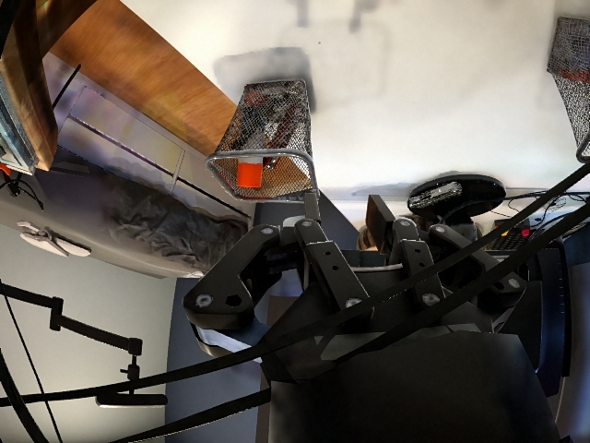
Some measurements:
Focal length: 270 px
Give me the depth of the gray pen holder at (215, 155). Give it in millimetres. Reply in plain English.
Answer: The depth at the gray pen holder at (215, 155) is 214 millimeters.
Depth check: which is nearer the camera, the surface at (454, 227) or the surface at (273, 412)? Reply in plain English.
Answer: From the camera's viewpoint, the closer of the surface at (454, 227) and the surface at (273, 412) is the surface at (273, 412).
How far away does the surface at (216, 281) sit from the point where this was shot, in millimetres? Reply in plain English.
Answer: Seen from the camera, the surface at (216, 281) lies at a depth of 90 millimeters.
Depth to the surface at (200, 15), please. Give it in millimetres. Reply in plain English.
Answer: As far as I can tell, the surface at (200, 15) is 179 millimeters from the camera.
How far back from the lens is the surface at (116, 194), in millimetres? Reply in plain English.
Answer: From where the picture was taken, the surface at (116, 194) is about 1184 millimeters away.
